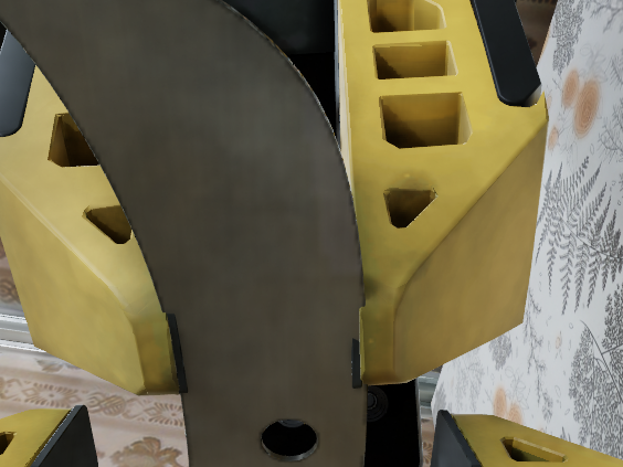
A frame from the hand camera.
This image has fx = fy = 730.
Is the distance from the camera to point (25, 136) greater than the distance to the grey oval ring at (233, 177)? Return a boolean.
true

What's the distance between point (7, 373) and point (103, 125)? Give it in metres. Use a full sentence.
The direct distance between point (7, 373) and point (103, 125) works out to 0.83 m.

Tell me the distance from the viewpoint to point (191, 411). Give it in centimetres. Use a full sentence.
The depth of point (191, 411) is 8 cm.

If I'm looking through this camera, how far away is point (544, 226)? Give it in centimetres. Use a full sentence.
Along the camera's viewing axis, point (544, 226) is 55 cm out.

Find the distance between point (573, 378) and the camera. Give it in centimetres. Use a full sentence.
Relative to the camera, point (573, 378) sits at a depth of 46 cm.

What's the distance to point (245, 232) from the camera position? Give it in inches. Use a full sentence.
The estimated depth of point (245, 232) from the camera is 3 in.

